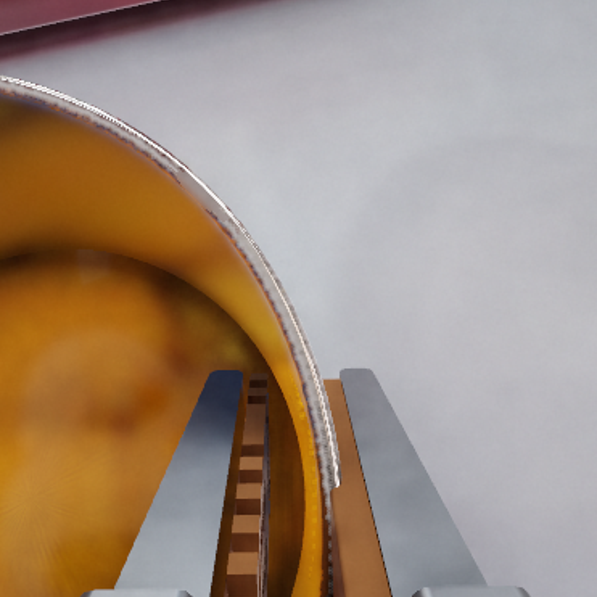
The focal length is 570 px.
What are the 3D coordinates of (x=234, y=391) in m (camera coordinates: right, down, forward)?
(-0.007, 0.011, 0.064)

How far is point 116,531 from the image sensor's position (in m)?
0.090

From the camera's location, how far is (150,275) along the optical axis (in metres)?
0.104

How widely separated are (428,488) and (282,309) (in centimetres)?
2.0

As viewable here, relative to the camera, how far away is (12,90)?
59 millimetres

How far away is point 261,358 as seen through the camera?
0.101 m

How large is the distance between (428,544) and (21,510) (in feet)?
0.242

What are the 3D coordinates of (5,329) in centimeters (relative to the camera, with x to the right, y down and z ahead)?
(-5.2, 0.5, 9.9)

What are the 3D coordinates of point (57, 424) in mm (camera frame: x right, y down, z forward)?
(-41, 21, 95)

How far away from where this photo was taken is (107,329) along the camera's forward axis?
98 millimetres

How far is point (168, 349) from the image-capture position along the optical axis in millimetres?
100

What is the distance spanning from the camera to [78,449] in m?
0.094

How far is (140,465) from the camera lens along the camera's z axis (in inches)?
3.69

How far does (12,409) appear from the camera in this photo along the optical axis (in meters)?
0.095
